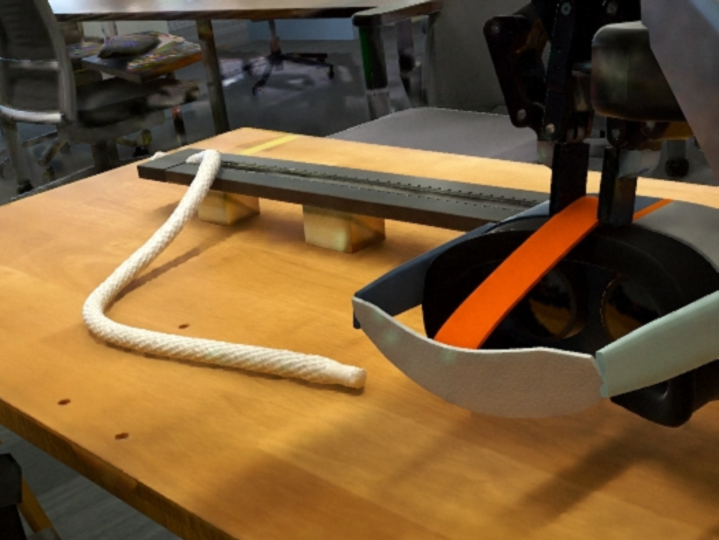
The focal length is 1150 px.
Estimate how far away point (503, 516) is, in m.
0.574
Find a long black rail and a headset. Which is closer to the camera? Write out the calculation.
Long black rail: at (356, 215), depth ≈ 96.9 cm
Headset: at (634, 306), depth ≈ 56.3 cm
Depths: 56.3 < 96.9
Answer: headset
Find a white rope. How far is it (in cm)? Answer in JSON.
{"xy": [225, 354], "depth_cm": 79.0}
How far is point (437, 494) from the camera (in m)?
0.603
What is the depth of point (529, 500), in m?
0.583
